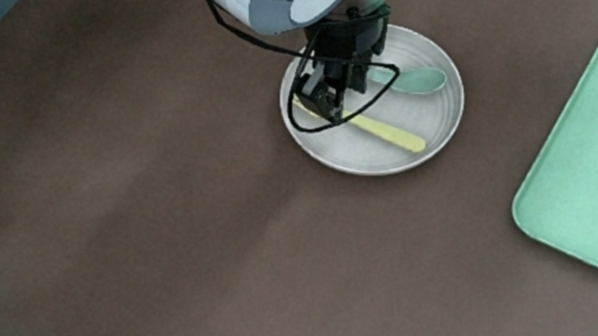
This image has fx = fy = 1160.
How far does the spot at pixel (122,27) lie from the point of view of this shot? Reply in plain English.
The spot at pixel (122,27) sits 1.37 m from the camera.

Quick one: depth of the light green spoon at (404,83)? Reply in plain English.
Along the camera's viewing axis, the light green spoon at (404,83) is 1.29 m out.

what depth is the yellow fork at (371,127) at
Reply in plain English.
The range from the camera to the yellow fork at (371,127) is 1.25 m.

